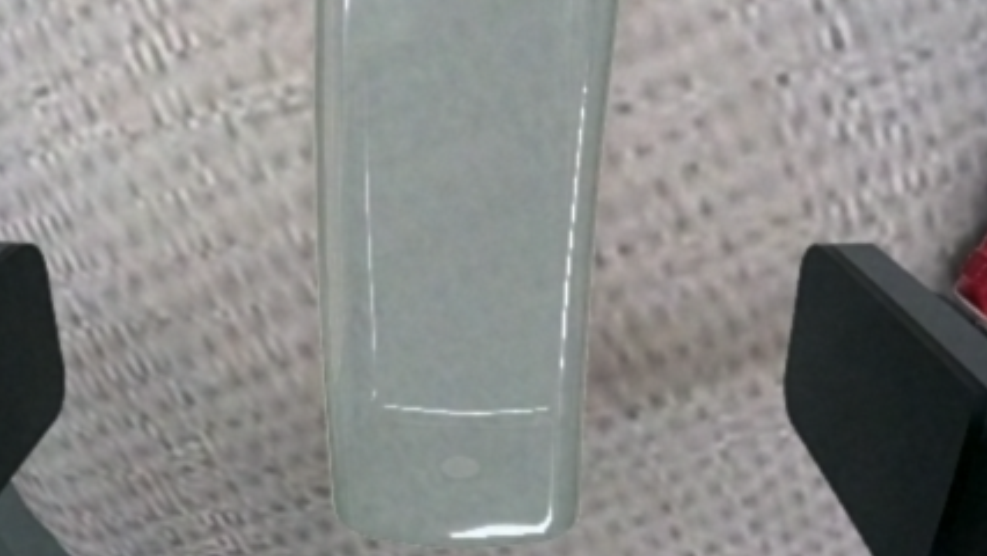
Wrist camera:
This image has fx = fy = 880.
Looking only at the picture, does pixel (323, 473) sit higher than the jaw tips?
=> No.
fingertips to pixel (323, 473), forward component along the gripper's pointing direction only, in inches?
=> 4.7 in in the pointing direction.
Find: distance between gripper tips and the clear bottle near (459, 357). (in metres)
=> Distance is 0.068 m.
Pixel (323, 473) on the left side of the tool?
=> Yes.
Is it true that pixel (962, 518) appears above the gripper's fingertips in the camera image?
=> No.
